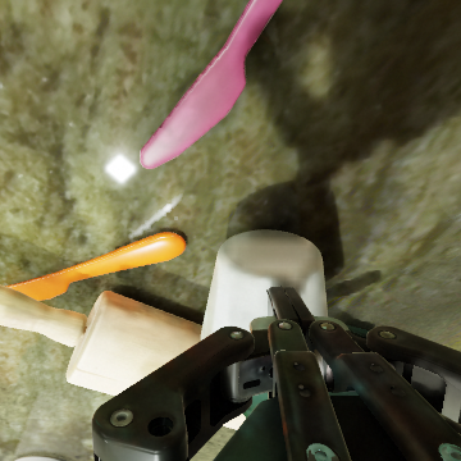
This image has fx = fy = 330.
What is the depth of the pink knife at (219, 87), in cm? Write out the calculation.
Actual size ≈ 2.2 cm
Edge pixels: (200, 74), (236, 100)
Size in the image = √((236 − 200)² + (100 − 74)²) = 44 px
Distance = focal length × actual size / size in the image = 330 × 2.2 / 44 = 16.5 cm
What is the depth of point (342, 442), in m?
0.067
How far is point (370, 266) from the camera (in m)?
0.236
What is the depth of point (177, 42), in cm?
15.5
